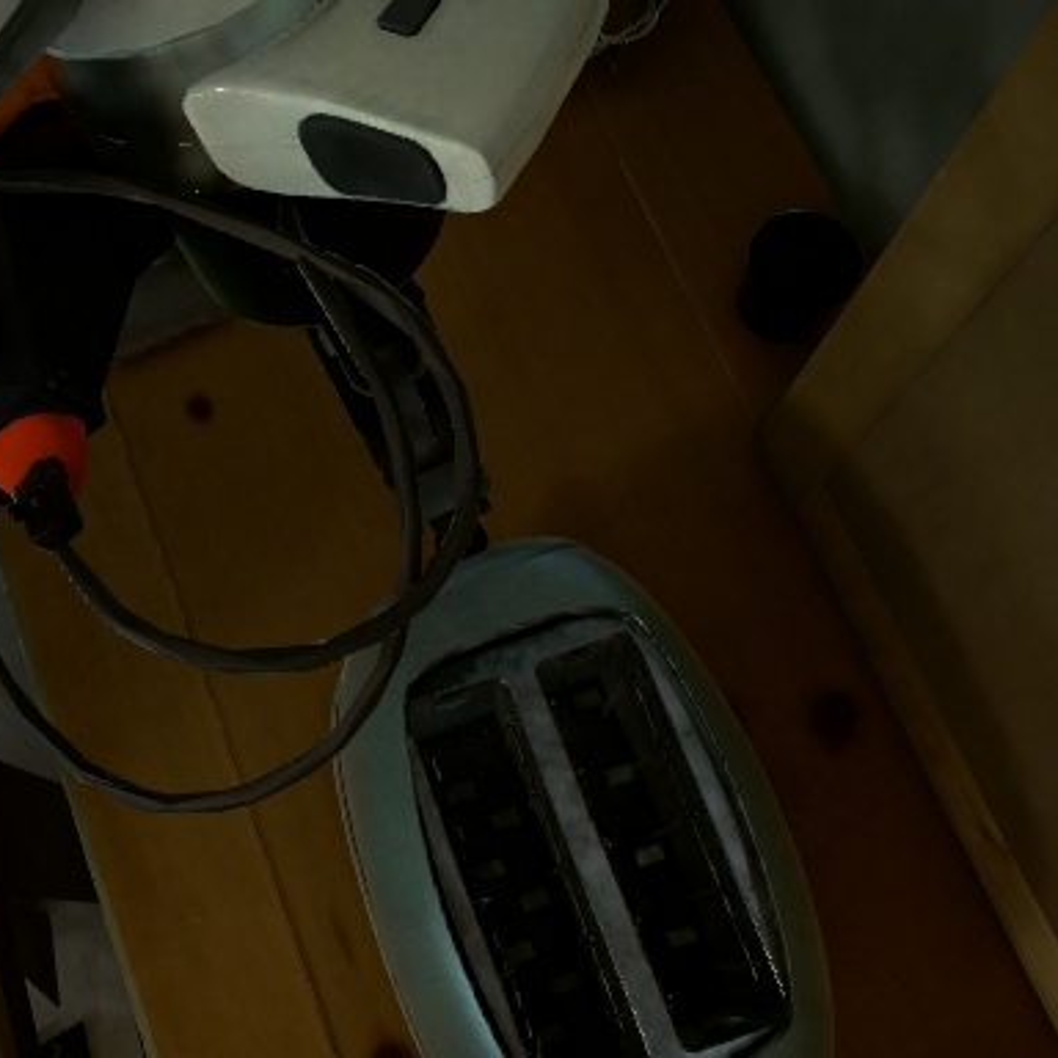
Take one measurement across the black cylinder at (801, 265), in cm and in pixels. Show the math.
True size ≈ 6.8 cm
Edges: (757, 332), (834, 217)
Size in the image = √((834 - 757)² + (332 - 217)²) = 138 px
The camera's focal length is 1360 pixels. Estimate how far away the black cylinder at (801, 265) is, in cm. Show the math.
Distance from the camera = focal length · true size / size in the image = 1360 · 6.8 / 138 = 67.0 cm
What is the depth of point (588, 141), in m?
0.76
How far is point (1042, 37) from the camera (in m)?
0.41
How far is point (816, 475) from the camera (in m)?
0.65
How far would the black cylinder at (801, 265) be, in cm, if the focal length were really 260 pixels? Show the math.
Distance from the camera = focal length · true size / size in the image = 260 · 6.8 / 138 = 12.8 cm
